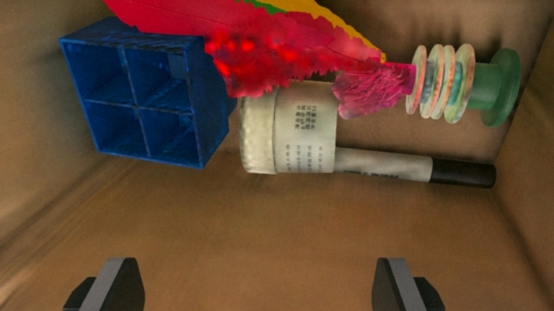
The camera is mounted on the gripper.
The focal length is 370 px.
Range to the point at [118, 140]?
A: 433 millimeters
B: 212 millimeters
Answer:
B
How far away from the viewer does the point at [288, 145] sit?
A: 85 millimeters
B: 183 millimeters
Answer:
B
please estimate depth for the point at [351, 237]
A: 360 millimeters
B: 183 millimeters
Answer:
B
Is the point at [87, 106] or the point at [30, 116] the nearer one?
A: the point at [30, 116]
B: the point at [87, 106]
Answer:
A
